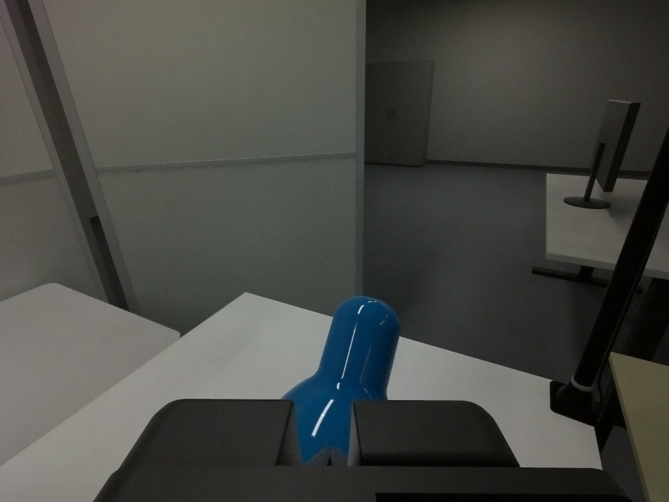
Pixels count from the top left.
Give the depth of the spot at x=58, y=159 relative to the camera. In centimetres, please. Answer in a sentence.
Relative to the camera, the spot at x=58, y=159 sits at a depth of 107.2 centimetres.
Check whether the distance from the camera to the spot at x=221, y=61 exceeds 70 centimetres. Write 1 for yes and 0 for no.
1
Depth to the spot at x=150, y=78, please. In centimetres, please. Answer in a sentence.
The z-distance from the camera to the spot at x=150, y=78 is 104.8 centimetres.
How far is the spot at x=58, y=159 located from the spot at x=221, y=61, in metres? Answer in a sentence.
The spot at x=58, y=159 and the spot at x=221, y=61 are 0.602 metres apart.
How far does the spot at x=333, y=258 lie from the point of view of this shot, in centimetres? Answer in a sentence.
From where the picture was taken, the spot at x=333, y=258 is about 144.4 centimetres away.
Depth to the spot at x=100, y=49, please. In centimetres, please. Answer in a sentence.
The spot at x=100, y=49 sits 99.3 centimetres from the camera.
